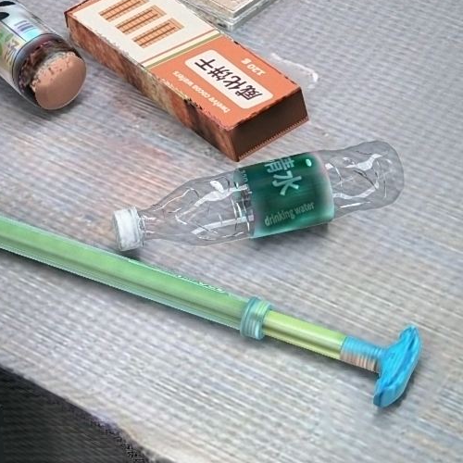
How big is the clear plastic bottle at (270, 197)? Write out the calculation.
Real span ~ 21.4 cm
Opposite edges: (141, 227), (402, 167)
Span in pixels = sqrt((402 - 141)**2 + (227 - 167)**2) = 268 px
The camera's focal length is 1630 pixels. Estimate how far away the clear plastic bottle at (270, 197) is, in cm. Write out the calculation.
Depth = focal length * real span / span in pixels = 1630 * 21.4 / 268 = 130.2 cm
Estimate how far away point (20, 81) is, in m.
1.416
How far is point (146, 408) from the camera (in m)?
1.198
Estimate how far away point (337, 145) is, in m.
1.390
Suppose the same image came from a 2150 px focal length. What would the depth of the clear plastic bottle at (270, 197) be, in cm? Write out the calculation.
Depth = focal length * real span / span in pixels = 2150 * 21.4 / 268 = 171.7 cm
